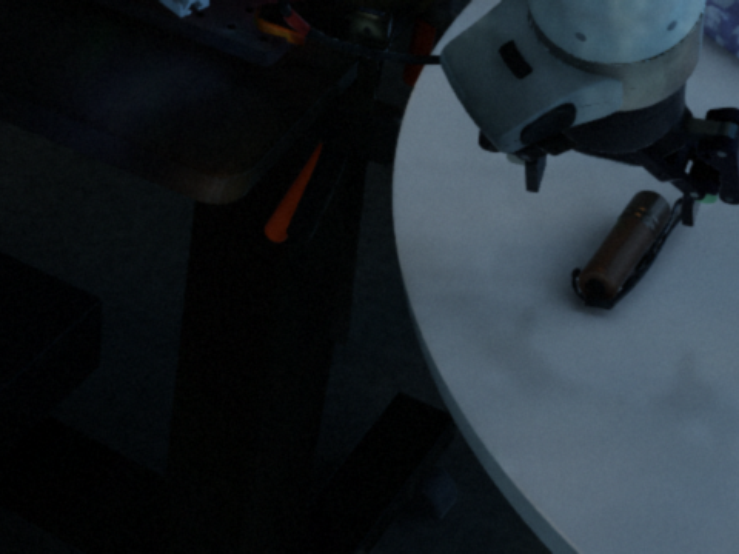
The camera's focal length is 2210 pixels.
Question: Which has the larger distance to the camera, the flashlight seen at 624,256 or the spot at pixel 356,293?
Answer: The spot at pixel 356,293, it's more distant.

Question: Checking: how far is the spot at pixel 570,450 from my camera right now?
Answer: 1.23 m, roughly.

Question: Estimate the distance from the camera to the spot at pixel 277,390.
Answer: About 1.83 m from the camera.

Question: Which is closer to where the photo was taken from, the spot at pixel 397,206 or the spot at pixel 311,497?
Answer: the spot at pixel 397,206

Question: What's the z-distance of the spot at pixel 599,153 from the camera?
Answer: Roughly 1.22 m.

